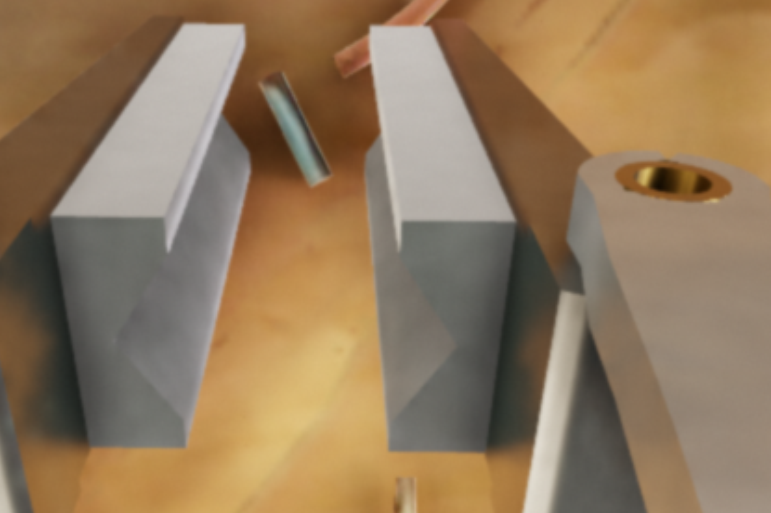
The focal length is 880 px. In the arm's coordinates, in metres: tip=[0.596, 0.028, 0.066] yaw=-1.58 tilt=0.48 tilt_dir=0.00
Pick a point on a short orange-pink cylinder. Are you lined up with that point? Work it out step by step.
Short orange-pink cylinder: at (420, 15)
Spot straight below the gripper: (308, 116)
Error right in the image ≈ 0.015 m
Error up in the image ≈ 0.012 m
Image right, in the arm's axes = (cos(yaw), sin(yaw)) = (cos(-1.58), sin(-1.58)) = (-0.009, -1.000)
Image up, in the arm's axes = (-sin(yaw), cos(yaw)) = (1.000, -0.009)
Move = error right × image right + error up × image up = 0.015 × (-0.009, -1.000) + 0.012 × (1.000, -0.009) = (0.012, -0.015) m
Target = tip + move = (0.596, 0.028) + (0.012, -0.015) = (0.608, 0.013) m
Length of the move = √(0.012² + (-0.015)²) = 0.019 m
Lined up (within 0.02 m)? 0.019 < 0.02, so yes
